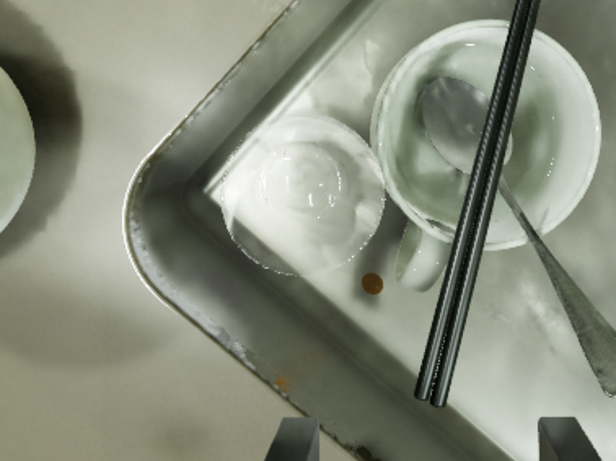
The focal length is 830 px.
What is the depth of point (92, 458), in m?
0.277
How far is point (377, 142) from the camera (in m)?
0.388
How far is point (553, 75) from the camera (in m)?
0.429
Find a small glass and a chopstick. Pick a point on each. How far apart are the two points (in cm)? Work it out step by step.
Small glass: at (292, 217), depth ≈ 44.6 cm
Chopstick: at (437, 399), depth ≈ 39.5 cm
Gap in the image plane ≈ 11.3 cm
Depth gap = 44.6 - 39.5 = 5.1 cm
Total distance = √(gap in the image plane² + depth gap²) = √(11.3² + 5.1²) = 12.4 cm
